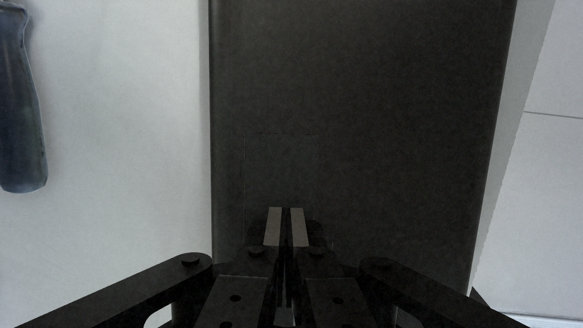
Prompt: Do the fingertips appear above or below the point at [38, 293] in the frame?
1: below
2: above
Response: 2

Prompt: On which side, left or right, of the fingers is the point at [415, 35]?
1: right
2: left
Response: 1

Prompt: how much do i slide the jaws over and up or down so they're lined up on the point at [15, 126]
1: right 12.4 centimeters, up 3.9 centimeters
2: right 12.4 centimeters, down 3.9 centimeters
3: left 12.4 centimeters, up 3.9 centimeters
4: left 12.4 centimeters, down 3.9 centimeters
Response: 3

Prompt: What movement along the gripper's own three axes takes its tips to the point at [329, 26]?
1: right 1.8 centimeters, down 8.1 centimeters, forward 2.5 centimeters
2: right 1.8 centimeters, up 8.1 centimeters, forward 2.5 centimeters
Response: 2

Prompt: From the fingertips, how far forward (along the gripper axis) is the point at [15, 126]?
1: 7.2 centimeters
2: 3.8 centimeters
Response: 2

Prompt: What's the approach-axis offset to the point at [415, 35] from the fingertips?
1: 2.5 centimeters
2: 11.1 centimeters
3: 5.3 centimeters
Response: 1

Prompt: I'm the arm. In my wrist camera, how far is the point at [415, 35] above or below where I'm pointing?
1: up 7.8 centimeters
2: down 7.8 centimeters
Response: 1

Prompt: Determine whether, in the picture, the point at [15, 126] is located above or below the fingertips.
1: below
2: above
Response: 2

